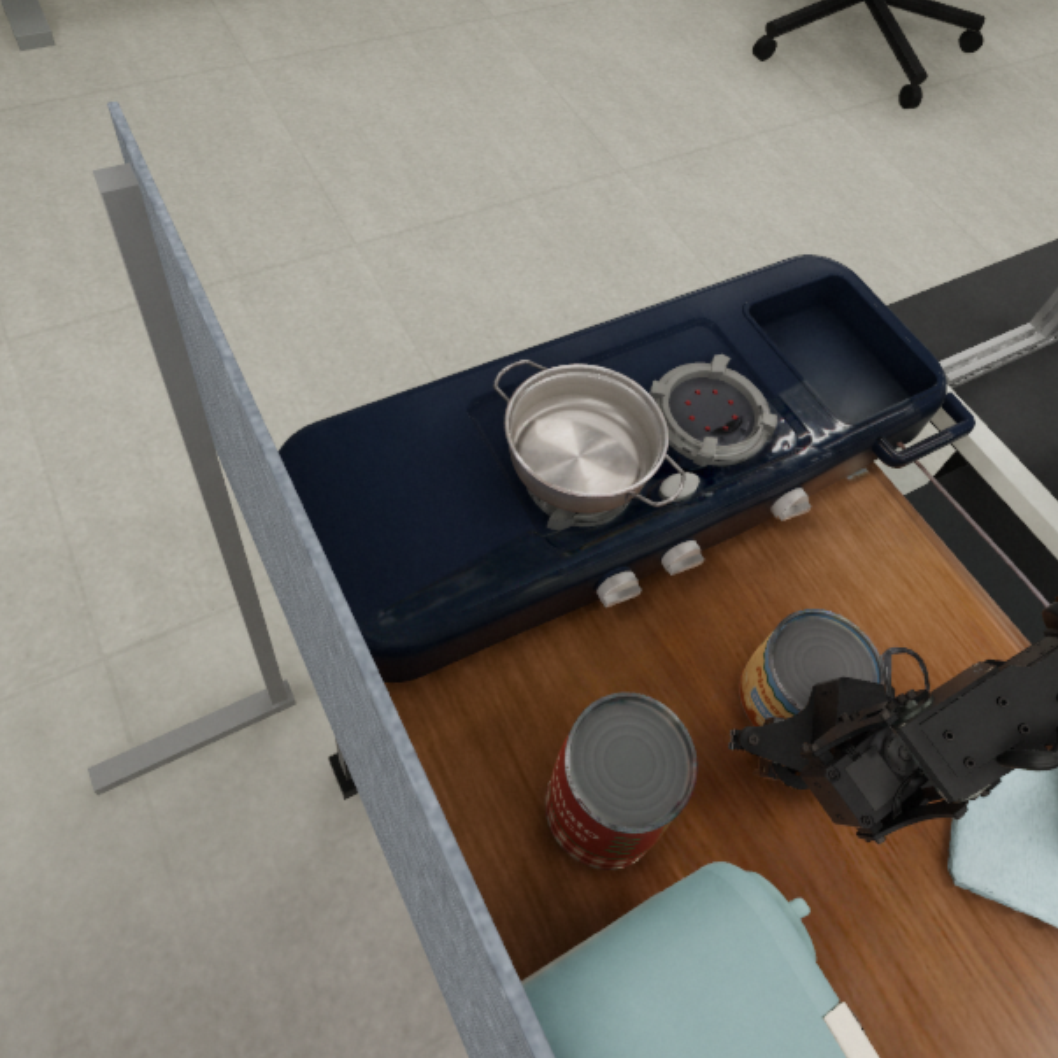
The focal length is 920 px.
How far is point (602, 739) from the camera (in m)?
0.458
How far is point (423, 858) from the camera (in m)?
0.378
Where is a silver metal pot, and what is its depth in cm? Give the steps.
Location: (611, 451)
Opposite edges: (507, 441), (666, 426)
Size in pixels = sqrt((666 - 507)**2 + (441 - 426)**2) = 160 px
True size ~ 10.0 cm
Distance from the camera = focal length * true size / size in pixels = 920 * 10.0 / 160 = 57.5 cm
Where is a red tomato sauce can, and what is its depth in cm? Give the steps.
Location: (627, 799)
Opposite edges: (559, 751), (680, 812)
Size in pixels = sqrt((680 - 559)**2 + (812 - 751)**2) = 136 px
True size ~ 6.4 cm
Distance from the camera = focal length * true size / size in pixels = 920 * 6.4 / 136 = 43.3 cm
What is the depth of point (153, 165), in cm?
178.0
